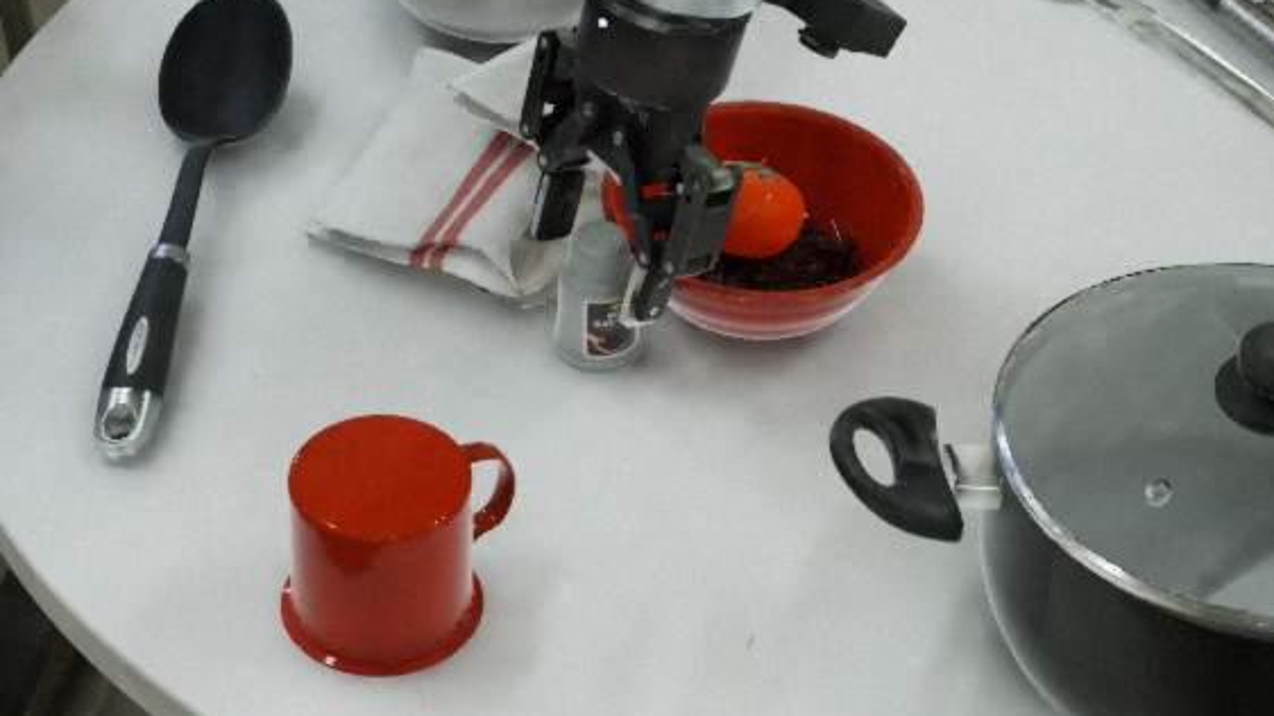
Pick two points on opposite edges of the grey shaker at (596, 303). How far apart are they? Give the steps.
True size ≈ 7.8 cm
Endpoints: (596, 220), (596, 373)
Size in the image = 373 - 220 = 153 px
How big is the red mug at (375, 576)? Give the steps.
True size ≈ 11.6 cm
Endpoints: (349, 674), (418, 419)
Size in the image = sqrt((418 - 349)^2 + (674 - 419)^2) = 264 px
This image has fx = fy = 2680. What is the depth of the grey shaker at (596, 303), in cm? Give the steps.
Distance from the camera = focal length * true size / size in the image = 2680 * 7.8 / 153 = 136.6 cm
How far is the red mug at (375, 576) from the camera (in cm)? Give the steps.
Distance from the camera = focal length * true size / size in the image = 2680 * 11.6 / 264 = 117.8 cm
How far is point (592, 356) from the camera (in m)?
1.33
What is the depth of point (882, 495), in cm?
112.1
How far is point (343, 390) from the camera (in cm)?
131.4
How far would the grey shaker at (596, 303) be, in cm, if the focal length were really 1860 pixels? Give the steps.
Distance from the camera = focal length * true size / size in the image = 1860 * 7.8 / 153 = 94.8 cm
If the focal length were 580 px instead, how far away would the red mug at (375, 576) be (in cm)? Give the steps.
Distance from the camera = focal length * true size / size in the image = 580 * 11.6 / 264 = 25.5 cm
